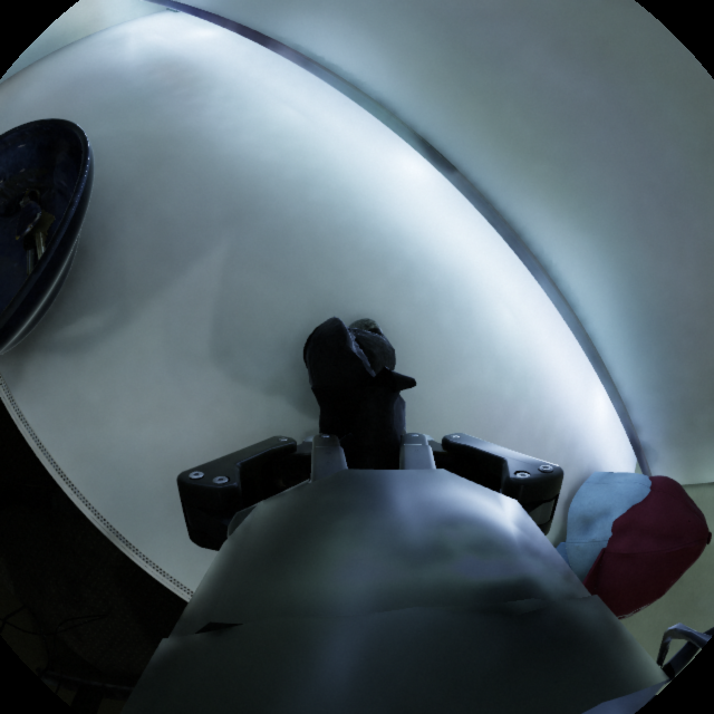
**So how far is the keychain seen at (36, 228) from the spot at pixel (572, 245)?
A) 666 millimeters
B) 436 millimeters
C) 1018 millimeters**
B

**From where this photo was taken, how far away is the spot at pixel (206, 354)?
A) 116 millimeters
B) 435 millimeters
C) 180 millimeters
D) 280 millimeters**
C

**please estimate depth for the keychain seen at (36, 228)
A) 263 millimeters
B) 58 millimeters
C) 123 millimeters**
C

